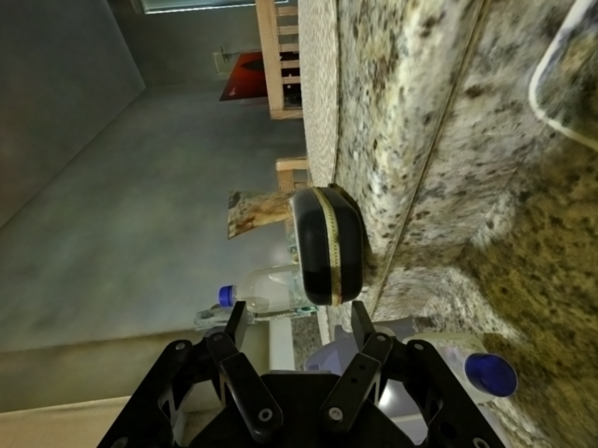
Find the depth of the spot at pixel x=317, y=402.
10.2 centimetres
How far would I have to move to get from the black case at pixel x=315, y=216 to the spot at pixel x=490, y=55 in a straight line?
14.7 centimetres
What's the z-distance of the black case at pixel x=315, y=216 from the camera?
21.2 centimetres
The wooden chair at pixel x=266, y=38 vs the spot at pixel x=202, y=375: is the first one farther from the camera? Yes or no?
yes
